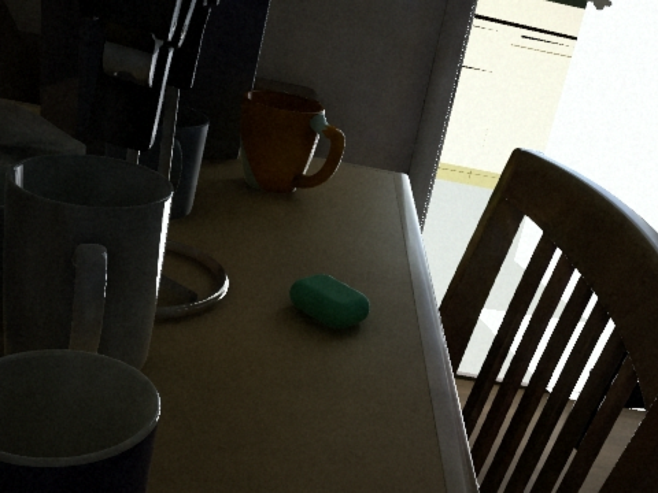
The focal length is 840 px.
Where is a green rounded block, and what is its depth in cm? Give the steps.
Location: (314, 297)
Edge pixels: (295, 282), (364, 320)
Apparent size = √((364 - 295)² + (320 - 282)²) = 79 px
True size ≈ 6.0 cm
Depth = focal length × true size / apparent size = 840 × 6.0 / 79 = 63.8 cm
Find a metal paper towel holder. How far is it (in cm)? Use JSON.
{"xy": [187, 308], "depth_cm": 60.0}
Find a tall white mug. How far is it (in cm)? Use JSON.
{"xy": [63, 229], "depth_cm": 43.9}
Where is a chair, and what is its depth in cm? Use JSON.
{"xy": [592, 244], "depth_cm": 72.4}
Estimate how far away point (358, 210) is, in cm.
89.5
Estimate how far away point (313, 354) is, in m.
0.59
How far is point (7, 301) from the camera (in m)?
0.47
